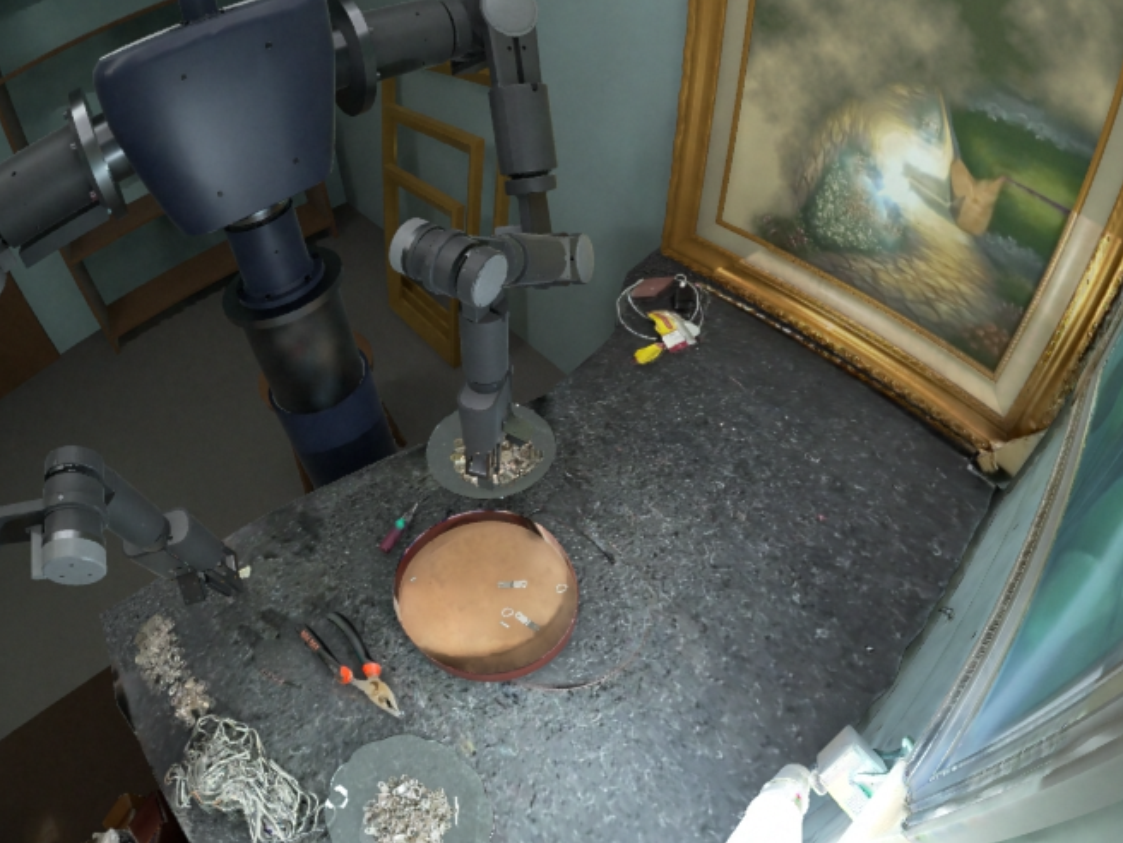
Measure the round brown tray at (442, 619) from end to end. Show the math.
Physical span ≈ 22.3 cm
Endpoints: (407, 636), (566, 557)
Span in the image = √((566 − 407)² + (636 − 557)²) = 178 px
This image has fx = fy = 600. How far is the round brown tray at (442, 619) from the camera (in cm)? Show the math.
Depth = focal length × physical span / span in the image = 600 × 22.3 / 178 = 75.2 cm
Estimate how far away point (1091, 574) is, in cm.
22.8
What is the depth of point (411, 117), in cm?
170.8
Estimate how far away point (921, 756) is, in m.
0.299
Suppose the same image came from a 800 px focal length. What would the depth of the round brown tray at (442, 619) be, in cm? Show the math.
Depth = focal length × physical span / span in the image = 800 × 22.3 / 178 = 100.2 cm
